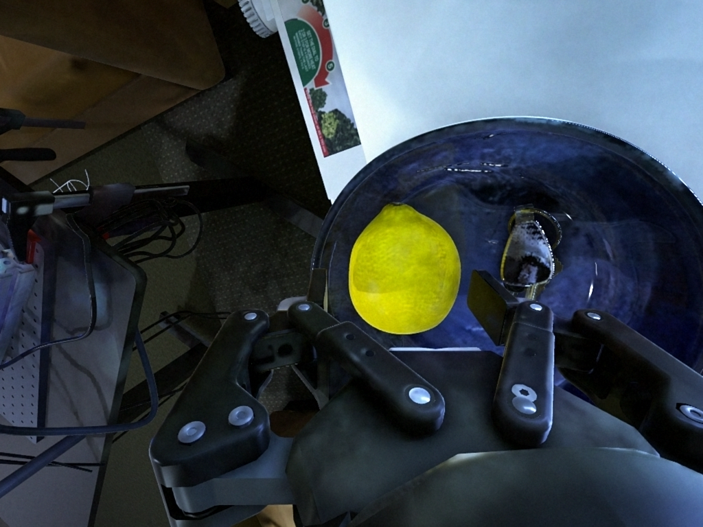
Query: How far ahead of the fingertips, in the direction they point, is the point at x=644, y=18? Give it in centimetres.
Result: 3.2 cm.
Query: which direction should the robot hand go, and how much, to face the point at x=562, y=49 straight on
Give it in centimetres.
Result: Slide 9.1 cm right and 11.4 cm up.
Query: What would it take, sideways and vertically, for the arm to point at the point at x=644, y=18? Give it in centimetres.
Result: Shift 12.2 cm right and 12.5 cm up.
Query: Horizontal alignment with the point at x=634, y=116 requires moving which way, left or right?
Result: The point at x=634, y=116? right.
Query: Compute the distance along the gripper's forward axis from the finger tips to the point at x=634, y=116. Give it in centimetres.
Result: 2.6 cm or so.
